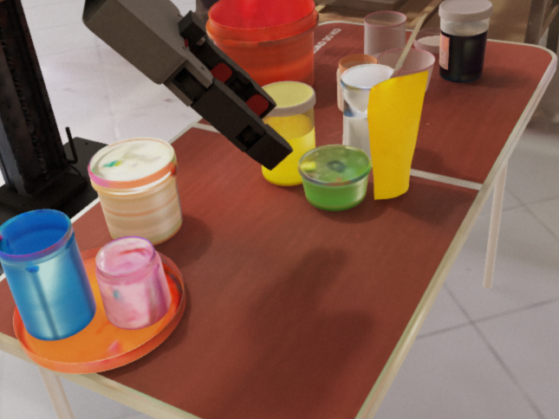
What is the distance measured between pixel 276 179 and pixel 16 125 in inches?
29.94

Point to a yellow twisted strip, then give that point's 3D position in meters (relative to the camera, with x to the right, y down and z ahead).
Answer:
(395, 143), at (0.183, -0.105, 1.117)

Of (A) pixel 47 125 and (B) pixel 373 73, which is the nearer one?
(B) pixel 373 73

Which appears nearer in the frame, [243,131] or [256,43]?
[243,131]

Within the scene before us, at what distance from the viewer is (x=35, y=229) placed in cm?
95.6

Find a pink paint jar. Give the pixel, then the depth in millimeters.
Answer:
(140,293), 927 millimeters

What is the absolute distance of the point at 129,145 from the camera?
1125mm

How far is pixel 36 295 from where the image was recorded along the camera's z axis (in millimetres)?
904

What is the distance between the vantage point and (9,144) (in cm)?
161.2

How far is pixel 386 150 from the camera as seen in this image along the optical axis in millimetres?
1117

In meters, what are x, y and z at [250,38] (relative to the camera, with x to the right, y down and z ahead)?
(-0.058, -0.337, 1.387)

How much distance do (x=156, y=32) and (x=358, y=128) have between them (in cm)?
52.0

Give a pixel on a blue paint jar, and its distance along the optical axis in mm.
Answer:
[49,300], 912 mm

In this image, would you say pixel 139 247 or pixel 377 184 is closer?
pixel 139 247

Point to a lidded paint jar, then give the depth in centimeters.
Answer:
[130, 211], 106.4 centimeters

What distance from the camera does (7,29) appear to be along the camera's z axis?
1.561 m

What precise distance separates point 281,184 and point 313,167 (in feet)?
0.282

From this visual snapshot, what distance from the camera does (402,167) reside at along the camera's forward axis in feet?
3.747

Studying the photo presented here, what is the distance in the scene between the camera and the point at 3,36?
4.983 ft

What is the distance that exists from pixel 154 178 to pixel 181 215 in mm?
120

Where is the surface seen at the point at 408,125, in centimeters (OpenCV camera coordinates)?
(20.5, -13.4, 112.3)
